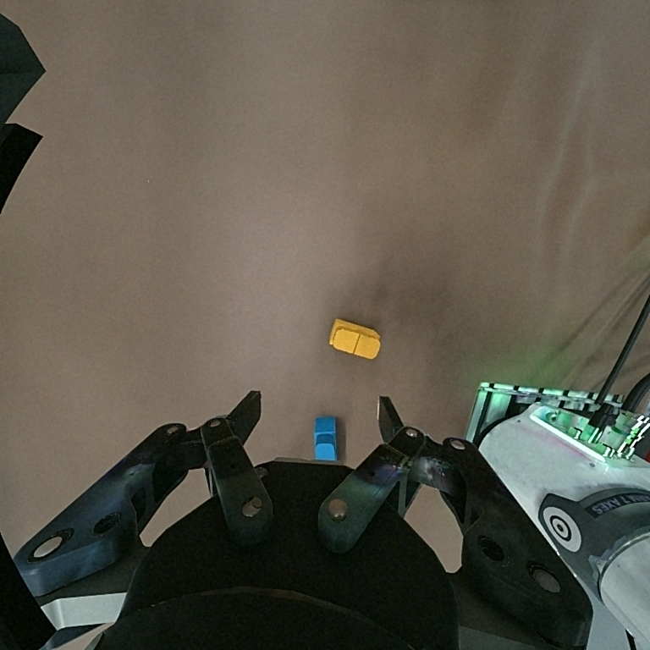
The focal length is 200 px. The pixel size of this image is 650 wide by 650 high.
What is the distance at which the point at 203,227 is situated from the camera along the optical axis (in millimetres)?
291

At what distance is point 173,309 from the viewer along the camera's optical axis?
0.314m

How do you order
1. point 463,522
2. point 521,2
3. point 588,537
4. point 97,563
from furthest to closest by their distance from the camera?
point 521,2, point 588,537, point 463,522, point 97,563

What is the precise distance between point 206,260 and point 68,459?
1.486 feet

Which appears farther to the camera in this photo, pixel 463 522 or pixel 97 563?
pixel 463 522

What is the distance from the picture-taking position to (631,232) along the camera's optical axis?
10.95 inches

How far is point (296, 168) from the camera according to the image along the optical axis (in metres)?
0.275

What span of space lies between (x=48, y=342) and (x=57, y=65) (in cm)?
38.0

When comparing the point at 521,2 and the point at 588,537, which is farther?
the point at 521,2

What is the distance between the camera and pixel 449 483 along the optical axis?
0.091 m

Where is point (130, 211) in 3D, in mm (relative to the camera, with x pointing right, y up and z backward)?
(-276, 162, -289)

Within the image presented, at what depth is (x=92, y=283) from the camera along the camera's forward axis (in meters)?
0.309

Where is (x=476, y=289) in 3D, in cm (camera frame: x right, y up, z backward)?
(22.1, 5.3, -29.8)

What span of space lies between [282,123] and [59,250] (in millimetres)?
372

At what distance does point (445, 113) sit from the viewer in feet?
0.852

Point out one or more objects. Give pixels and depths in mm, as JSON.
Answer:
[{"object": "yellow block", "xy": [340, 330], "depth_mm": 255}, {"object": "blue block", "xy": [326, 428], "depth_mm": 313}]

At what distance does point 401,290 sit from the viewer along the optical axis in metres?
0.301

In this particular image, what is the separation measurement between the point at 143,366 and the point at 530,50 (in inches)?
26.82
